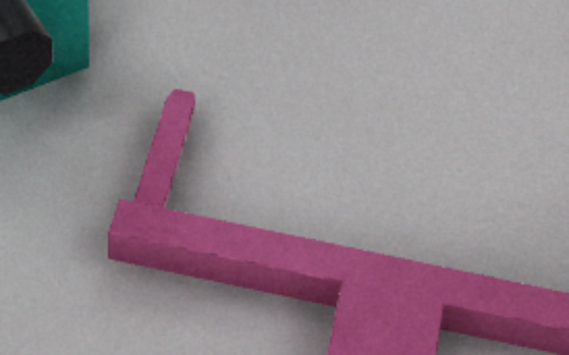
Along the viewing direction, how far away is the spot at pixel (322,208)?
329 mm

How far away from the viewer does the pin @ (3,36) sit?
283 mm

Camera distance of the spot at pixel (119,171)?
330 mm

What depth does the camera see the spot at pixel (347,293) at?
302 mm

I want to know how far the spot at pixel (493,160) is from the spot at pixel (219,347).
85 mm

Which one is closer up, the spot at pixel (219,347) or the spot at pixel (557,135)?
the spot at pixel (219,347)

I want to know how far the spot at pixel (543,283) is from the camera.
322 mm

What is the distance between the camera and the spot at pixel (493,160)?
343 mm

